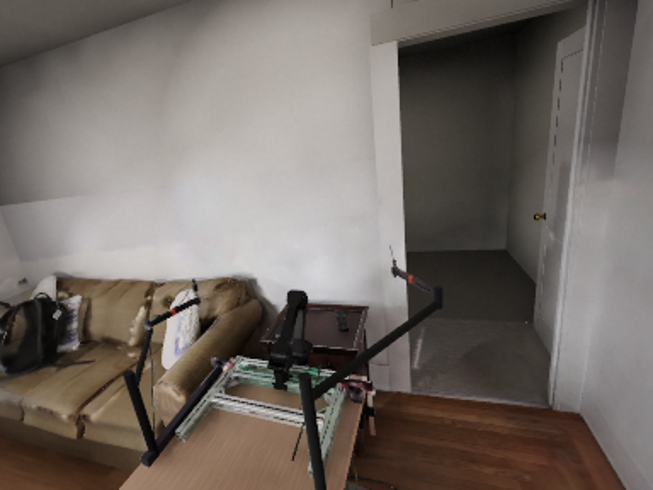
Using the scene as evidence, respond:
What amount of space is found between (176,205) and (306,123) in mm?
1050

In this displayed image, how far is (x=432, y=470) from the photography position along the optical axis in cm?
167.7

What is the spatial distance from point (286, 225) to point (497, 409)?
1.63m

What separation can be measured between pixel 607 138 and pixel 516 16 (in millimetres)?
653

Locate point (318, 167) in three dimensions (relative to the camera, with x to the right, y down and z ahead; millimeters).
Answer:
(-63, -436, 1828)

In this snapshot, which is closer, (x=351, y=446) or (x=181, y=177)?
(x=351, y=446)

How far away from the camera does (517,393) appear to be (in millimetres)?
2121

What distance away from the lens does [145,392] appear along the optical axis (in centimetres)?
157.0

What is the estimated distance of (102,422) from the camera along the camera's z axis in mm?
1432

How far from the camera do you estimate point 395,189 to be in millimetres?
1787

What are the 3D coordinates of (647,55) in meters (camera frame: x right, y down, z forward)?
(1.153, -0.697, 1.352)

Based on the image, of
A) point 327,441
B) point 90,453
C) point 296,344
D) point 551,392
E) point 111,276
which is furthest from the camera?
point 111,276

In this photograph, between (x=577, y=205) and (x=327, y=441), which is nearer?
(x=327, y=441)

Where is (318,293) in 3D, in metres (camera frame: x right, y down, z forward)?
(-0.072, 0.308, 2.085)

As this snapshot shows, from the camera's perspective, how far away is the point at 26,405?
1557 mm

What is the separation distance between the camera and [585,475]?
64.66 inches

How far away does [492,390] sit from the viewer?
2156mm

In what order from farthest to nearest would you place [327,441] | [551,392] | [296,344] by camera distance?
[551,392]
[296,344]
[327,441]

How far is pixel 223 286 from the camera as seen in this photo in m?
1.96

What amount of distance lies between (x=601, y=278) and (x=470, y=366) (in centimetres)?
100.0

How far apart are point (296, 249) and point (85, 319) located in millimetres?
1615

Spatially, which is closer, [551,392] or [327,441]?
[327,441]

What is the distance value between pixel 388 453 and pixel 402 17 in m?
2.15
